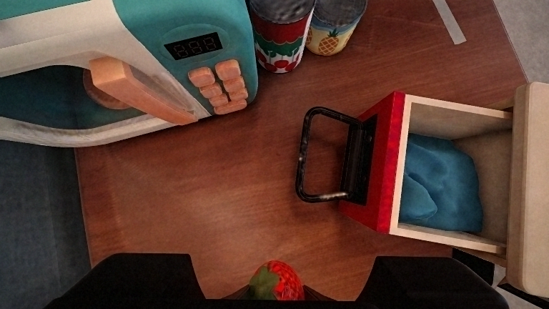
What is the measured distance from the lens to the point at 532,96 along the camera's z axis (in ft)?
0.446

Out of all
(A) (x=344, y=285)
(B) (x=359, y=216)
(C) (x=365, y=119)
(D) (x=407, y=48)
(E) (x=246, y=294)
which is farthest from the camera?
(D) (x=407, y=48)

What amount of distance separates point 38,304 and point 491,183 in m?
0.463

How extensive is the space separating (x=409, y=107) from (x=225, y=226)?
0.218 meters

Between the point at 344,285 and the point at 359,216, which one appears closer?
the point at 359,216

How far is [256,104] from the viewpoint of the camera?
0.238m

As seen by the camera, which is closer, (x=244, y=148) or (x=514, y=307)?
(x=244, y=148)

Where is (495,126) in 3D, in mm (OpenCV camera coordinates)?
(199, -25, 169)

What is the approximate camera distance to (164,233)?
8.63 inches

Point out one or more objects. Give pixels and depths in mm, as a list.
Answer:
- wooden drawer [368, 186]: 163 mm

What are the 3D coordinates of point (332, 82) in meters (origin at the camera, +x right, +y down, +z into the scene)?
(0.075, -0.093, 0.242)

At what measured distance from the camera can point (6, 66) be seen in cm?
9.4

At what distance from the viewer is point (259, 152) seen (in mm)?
231

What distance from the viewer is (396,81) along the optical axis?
0.799ft

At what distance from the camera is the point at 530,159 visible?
0.429 ft

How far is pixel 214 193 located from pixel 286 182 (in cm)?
8.7

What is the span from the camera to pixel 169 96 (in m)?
0.169

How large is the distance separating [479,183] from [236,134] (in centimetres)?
25.9
